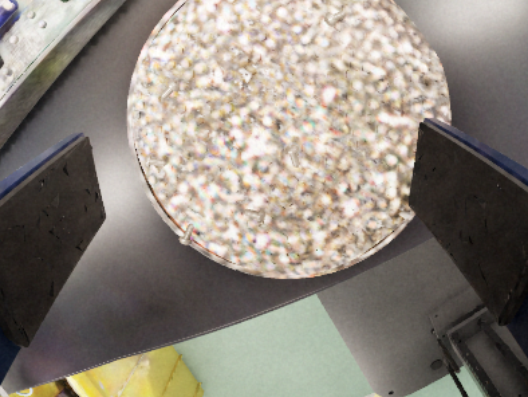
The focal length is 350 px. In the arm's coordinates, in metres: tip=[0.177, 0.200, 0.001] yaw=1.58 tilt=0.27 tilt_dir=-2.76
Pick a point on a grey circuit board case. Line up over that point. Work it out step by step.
Grey circuit board case: at (12, 23)
Going straight down, the gripper lands at: (266, 152)
Gap right in the picture ≈ -0.125 m
Gap up in the picture ≈ 0.076 m
Picture right, in the arm's axes = (cos(yaw), sin(yaw)) = (cos(1.58), sin(1.58)) = (-0.009, 1.000)
Picture up, in the arm's axes = (-sin(yaw), cos(yaw)) = (-1.000, -0.009)
Move = gap right × picture right + gap up × picture up = -0.125 × (-0.009, 1.000) + 0.076 × (-1.000, -0.009) = (-0.075, -0.126) m
Target = tip + move = (0.177, 0.200) + (-0.075, -0.126) = (0.102, 0.074) m
Distance to move = √((-0.075)² + (-0.126)²) = 0.147 m
Lined up to begin with (within 0.02 m)? 0.147 ≥ 0.02, so no
